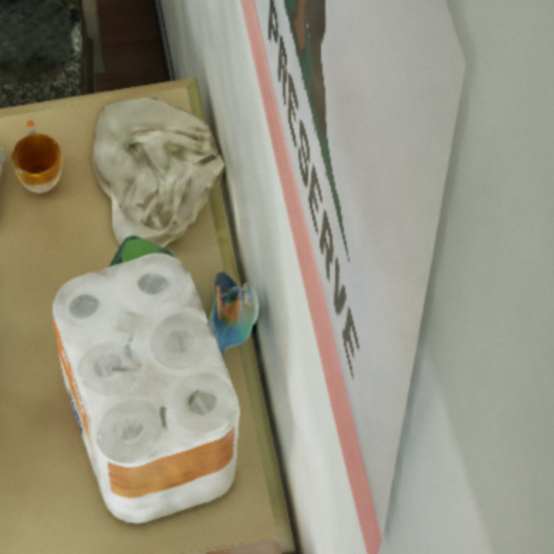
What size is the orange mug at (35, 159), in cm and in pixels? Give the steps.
Physical size ≈ 9.7 cm
Endpoints: (18, 142), (58, 181)
Apparent size = √((58 - 18)² + (181 - 142)²) = 56 px
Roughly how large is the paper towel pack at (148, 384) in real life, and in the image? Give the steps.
Physical size ≈ 40.6 cm
Endpoints: (109, 267), (189, 506)
Apparent size = √((189 - 109)² + (506 - 267)²) = 252 px
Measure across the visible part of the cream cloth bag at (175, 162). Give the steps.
Physical size ≈ 22.2 cm
Endpoints: (100, 186), (218, 149)
Apparent size = √((218 - 100)² + (186 - 149)²) = 124 px
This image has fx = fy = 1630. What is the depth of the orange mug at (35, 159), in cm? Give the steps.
Distance from the camera = focal length · physical size / apparent size = 1630 · 9.7 / 56 = 282.3 cm
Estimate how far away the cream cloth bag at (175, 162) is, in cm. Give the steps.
Distance from the camera = focal length · physical size / apparent size = 1630 · 22.2 / 124 = 291.8 cm
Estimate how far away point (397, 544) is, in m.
1.696
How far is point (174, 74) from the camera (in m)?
3.777
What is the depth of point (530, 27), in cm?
95.6
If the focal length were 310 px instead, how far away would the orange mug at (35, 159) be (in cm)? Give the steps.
Distance from the camera = focal length · physical size / apparent size = 310 · 9.7 / 56 = 53.7 cm
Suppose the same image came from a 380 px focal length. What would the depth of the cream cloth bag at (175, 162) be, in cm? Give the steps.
Distance from the camera = focal length · physical size / apparent size = 380 · 22.2 / 124 = 68.0 cm
